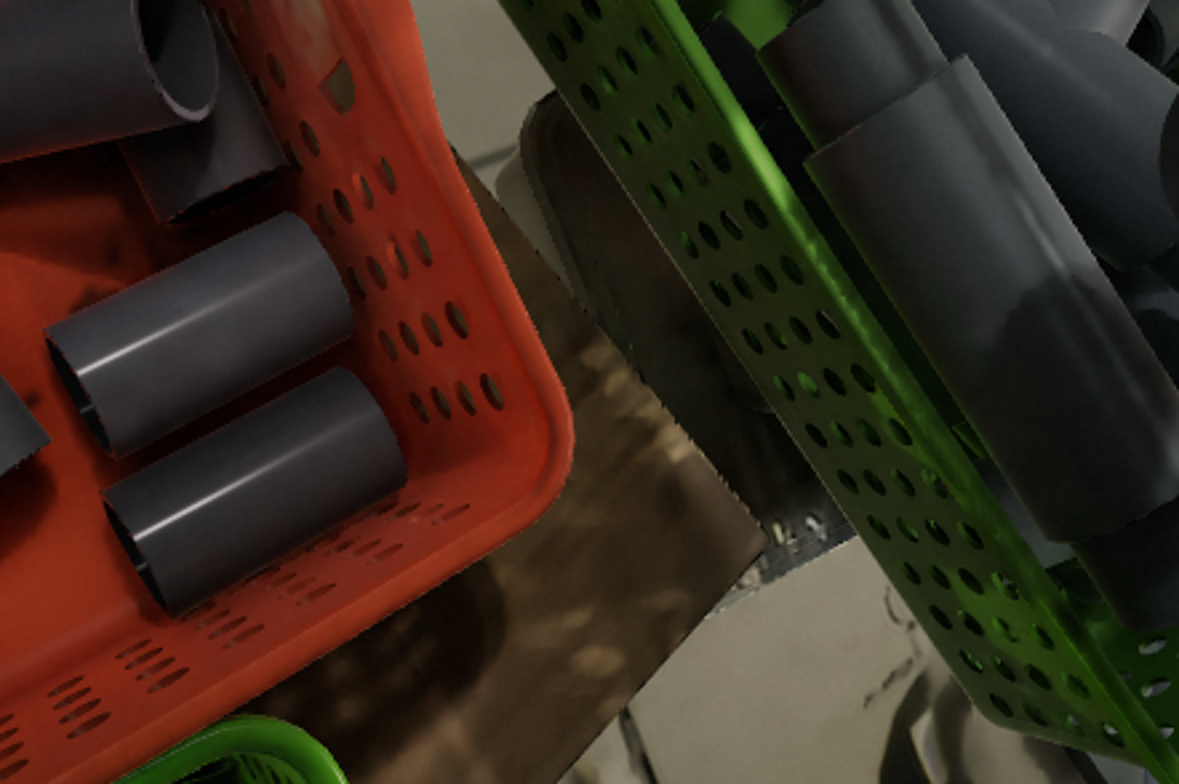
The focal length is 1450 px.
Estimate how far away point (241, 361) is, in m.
0.298
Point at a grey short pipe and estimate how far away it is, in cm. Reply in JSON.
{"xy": [252, 281], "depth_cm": 29.7}
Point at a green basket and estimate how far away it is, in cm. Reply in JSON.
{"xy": [854, 390], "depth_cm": 33.4}
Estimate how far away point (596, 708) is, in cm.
35.4
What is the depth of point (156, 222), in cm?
32.0
